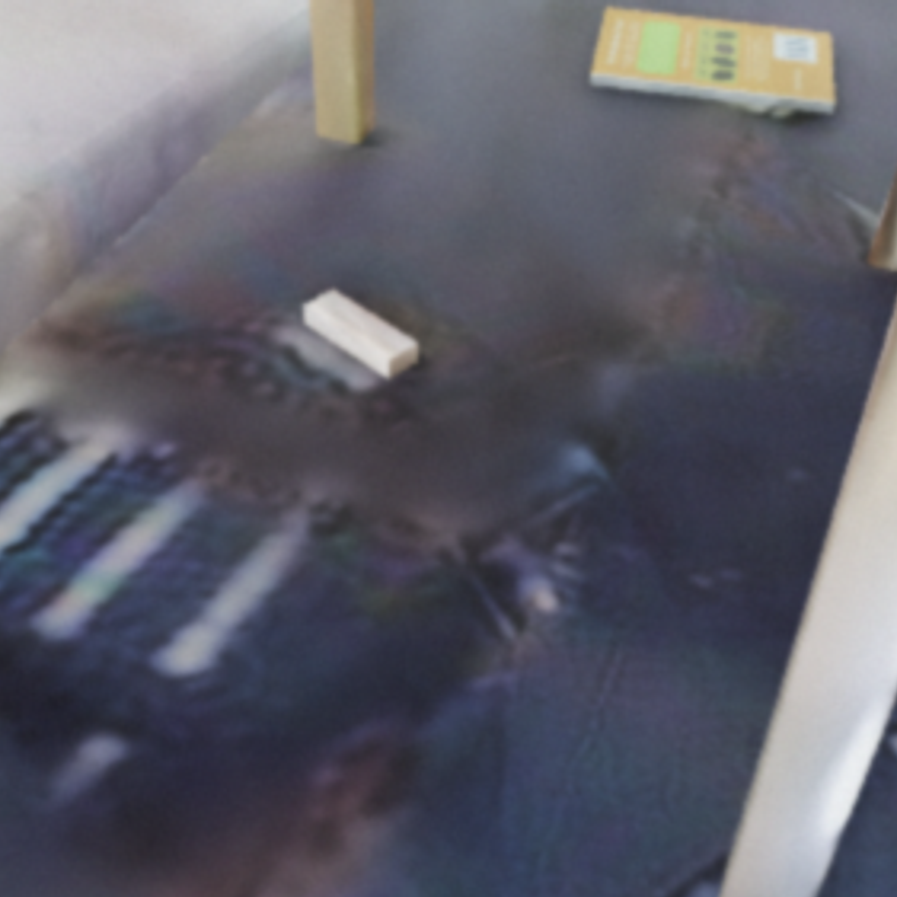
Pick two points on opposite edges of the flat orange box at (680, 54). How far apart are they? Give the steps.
True size ≈ 19.5 cm
Edge pixels: (597, 45), (832, 73)
Size in the image = sqrt((832 - 597)^2 + (73 - 45)^2) = 237 px
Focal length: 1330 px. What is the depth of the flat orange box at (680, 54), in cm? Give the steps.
Depth = focal length * true size / size in the image = 1330 * 19.5 / 237 = 109.4 cm
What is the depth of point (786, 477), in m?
0.749
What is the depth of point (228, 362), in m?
0.800
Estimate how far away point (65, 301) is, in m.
0.837
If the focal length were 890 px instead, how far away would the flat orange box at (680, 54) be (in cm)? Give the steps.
Depth = focal length * true size / size in the image = 890 * 19.5 / 237 = 73.2 cm
